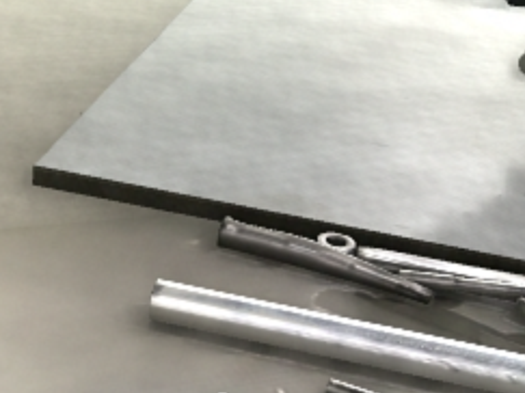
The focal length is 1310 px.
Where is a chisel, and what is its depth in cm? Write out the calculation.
Pixel: (353, 270)
Edge pixels: (218, 230), (427, 287)
Size in pixels = √((427 - 218)² + (287 - 230)²) = 217 px
Actual size ≈ 14.6 cm
Depth = focal length · actual size / size in pixels = 1310 · 14.6 / 217 = 88.1 cm
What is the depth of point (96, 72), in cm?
117.2
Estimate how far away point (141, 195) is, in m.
0.942
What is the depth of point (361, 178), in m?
1.003
